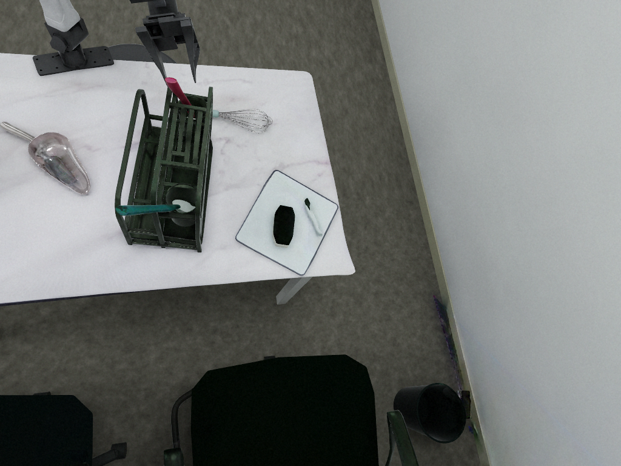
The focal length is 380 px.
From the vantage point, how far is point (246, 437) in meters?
1.088

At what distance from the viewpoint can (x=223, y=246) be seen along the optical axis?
3.326 feet

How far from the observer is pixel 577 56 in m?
1.230

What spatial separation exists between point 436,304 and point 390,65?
4.981 ft

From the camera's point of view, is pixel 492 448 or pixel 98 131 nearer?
pixel 98 131

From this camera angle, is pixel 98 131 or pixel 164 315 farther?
pixel 164 315

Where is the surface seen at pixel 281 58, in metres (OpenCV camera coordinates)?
(-0.171, -1.038, 2.248)

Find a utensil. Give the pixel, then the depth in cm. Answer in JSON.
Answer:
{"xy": [184, 204], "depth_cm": 90.1}

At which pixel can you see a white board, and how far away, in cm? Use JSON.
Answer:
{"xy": [258, 221], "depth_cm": 106.0}

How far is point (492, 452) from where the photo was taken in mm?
1624

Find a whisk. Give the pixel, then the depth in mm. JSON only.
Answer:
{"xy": [215, 113], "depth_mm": 1127}

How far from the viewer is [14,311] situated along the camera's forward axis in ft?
4.723

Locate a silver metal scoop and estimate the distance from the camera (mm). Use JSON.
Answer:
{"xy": [51, 153], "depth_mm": 984}

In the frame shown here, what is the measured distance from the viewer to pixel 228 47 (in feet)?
7.135

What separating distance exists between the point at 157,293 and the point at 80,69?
2.898 ft

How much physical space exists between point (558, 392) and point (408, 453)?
696mm

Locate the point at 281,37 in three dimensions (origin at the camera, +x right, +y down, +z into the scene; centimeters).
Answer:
(-18.0, -119.1, 230.7)

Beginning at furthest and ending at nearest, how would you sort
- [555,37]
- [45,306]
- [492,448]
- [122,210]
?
[492,448] > [45,306] > [555,37] > [122,210]

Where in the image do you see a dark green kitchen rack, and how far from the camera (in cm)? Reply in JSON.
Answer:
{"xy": [164, 170], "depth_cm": 84.4}

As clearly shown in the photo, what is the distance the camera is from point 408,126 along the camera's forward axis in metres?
2.219

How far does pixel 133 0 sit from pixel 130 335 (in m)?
1.237

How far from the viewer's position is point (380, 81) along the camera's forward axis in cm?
239.1

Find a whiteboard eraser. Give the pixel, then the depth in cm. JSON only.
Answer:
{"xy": [281, 239], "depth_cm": 102.9}
